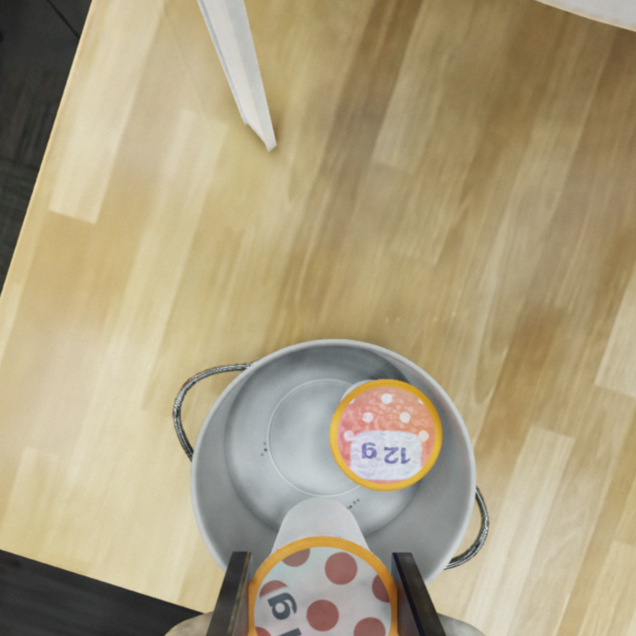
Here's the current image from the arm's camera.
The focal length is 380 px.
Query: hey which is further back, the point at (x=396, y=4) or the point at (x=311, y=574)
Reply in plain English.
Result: Of the point at (x=396, y=4) and the point at (x=311, y=574), the camera is farther from the point at (x=396, y=4).
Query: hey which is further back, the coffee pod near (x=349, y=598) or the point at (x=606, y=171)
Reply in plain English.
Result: Of the coffee pod near (x=349, y=598) and the point at (x=606, y=171), the camera is farther from the point at (x=606, y=171).
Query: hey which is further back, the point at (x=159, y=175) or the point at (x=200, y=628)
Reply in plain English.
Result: Of the point at (x=159, y=175) and the point at (x=200, y=628), the camera is farther from the point at (x=159, y=175).
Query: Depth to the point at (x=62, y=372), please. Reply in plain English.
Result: The camera is separated from the point at (x=62, y=372) by 211 mm.
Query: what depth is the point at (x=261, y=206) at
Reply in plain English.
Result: In this image, the depth of the point at (x=261, y=206) is roughly 213 mm.
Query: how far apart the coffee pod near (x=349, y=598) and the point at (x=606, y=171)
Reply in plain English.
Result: A string stretched from the coffee pod near (x=349, y=598) to the point at (x=606, y=171) would measure 251 mm.
